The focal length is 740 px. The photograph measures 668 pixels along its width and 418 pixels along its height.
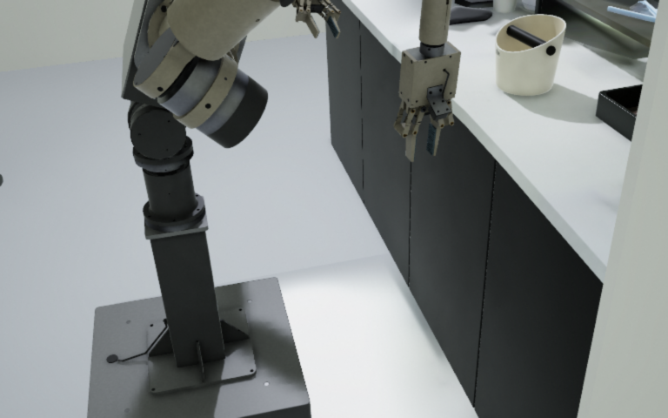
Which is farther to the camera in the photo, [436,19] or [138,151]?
[138,151]

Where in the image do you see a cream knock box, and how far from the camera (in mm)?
[540,50], 1602 mm

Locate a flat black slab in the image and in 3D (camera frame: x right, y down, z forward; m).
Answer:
(477, 16), at (0.415, -0.555, 2.132)

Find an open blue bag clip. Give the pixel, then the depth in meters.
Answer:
[621, 10], 1.732 meters

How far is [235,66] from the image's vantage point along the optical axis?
1051mm

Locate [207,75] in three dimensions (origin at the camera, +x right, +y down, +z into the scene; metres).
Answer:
(-0.174, -0.184, 1.018)

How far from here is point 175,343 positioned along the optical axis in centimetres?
176.5

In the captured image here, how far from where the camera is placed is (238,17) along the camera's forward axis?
91.7cm

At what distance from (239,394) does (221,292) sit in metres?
0.397

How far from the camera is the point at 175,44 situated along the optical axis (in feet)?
3.204

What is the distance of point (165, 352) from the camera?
1.846m

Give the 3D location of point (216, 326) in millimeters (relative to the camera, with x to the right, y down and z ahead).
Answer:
(-282, 282, 1767)

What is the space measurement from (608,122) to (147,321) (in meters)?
1.248

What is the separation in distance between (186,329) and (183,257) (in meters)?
0.208

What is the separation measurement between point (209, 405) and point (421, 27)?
3.416 ft

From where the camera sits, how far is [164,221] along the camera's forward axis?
1.587 metres

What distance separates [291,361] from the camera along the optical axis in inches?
71.75

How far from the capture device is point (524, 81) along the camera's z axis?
5.410 ft

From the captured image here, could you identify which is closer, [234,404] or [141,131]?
[141,131]

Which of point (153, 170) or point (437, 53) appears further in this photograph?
point (153, 170)
